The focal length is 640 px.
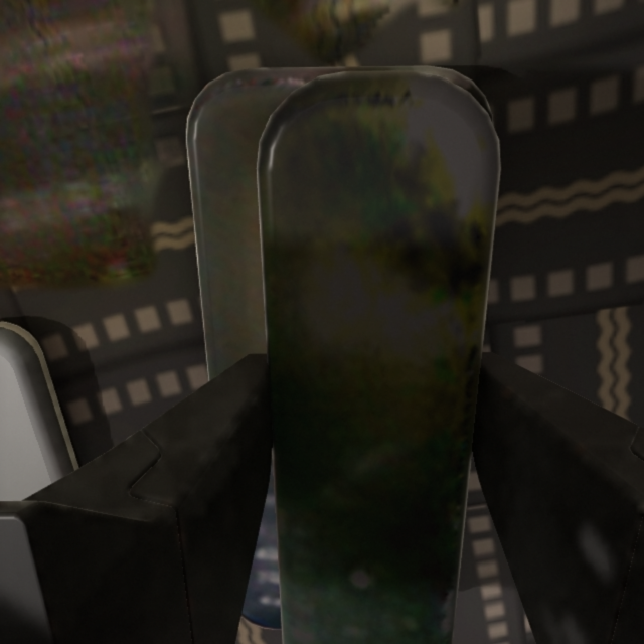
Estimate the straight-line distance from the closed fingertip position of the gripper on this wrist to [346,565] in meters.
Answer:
0.033

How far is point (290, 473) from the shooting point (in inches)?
4.14

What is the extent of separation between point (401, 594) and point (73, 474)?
0.237 feet

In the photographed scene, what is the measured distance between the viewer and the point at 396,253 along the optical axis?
8.8cm

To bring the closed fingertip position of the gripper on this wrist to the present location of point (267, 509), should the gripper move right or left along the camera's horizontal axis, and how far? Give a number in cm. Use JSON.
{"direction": "left", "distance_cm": 1.9}

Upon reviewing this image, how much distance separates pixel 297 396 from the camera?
9.9 cm

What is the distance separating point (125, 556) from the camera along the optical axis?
0.047 meters

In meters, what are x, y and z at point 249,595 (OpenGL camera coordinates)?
(-0.018, -0.068, -0.160)

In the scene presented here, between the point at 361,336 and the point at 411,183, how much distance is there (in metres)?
0.023

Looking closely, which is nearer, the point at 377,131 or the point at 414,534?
the point at 377,131

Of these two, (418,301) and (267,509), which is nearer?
(418,301)

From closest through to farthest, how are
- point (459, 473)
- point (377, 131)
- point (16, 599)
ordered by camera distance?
point (16, 599) → point (377, 131) → point (459, 473)

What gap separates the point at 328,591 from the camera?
0.115 m

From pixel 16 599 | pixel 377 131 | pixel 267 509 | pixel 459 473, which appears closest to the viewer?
pixel 16 599

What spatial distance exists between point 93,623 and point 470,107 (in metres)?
0.070

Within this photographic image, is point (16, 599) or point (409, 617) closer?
point (16, 599)

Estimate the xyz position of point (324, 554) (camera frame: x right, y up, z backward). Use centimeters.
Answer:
(0.0, -4.1, -11.2)

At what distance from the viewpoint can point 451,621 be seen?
0.118 m

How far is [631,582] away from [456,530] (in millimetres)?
50

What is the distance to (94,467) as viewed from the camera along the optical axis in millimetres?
65

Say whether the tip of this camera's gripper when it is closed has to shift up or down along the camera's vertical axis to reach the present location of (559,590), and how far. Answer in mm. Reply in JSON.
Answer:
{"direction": "down", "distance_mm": 21}

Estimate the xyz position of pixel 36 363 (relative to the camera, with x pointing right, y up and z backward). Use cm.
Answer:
(-6.3, -0.9, -14.1)

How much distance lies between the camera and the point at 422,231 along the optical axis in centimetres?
8.7

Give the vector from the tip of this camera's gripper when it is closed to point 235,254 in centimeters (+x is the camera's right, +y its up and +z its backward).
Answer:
(-2.3, 2.4, -1.5)

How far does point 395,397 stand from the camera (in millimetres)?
98

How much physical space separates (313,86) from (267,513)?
4.02 inches

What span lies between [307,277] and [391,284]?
0.039ft
